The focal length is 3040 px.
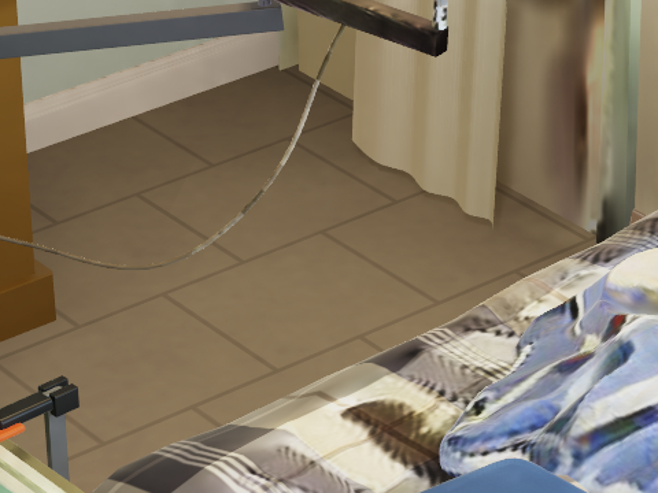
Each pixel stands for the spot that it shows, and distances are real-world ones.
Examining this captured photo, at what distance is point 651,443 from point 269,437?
386 millimetres

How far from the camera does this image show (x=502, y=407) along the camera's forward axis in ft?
10.187

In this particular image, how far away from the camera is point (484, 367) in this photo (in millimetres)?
3187

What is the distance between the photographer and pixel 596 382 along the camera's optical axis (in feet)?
10.029

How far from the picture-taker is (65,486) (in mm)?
2893

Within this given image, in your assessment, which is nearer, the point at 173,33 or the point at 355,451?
the point at 173,33

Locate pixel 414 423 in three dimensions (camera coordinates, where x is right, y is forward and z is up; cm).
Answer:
(8.7, 309.9, -18.1)

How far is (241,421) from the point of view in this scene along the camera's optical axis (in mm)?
3181

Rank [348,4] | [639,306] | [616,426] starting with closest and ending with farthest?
[348,4]
[616,426]
[639,306]

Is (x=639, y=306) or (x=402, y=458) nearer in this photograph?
(x=402, y=458)

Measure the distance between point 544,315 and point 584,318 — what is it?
74 millimetres

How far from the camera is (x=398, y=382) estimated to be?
10.421 ft

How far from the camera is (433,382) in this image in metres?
3.168

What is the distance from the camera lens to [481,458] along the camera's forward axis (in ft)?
9.872

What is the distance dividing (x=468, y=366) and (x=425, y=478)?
0.693ft

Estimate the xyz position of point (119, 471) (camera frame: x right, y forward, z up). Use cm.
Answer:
(-21.4, 311.2, -23.0)

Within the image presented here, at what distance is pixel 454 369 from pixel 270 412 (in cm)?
19.7

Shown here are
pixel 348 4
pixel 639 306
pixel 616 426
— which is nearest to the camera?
pixel 348 4

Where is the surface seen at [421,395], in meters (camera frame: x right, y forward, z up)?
(0.096, 3.142, -0.154)

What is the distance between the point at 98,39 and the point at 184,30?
3.15 inches

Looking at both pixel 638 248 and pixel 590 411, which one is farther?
pixel 638 248

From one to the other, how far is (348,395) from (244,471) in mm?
185

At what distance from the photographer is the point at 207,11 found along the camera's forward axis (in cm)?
281.3
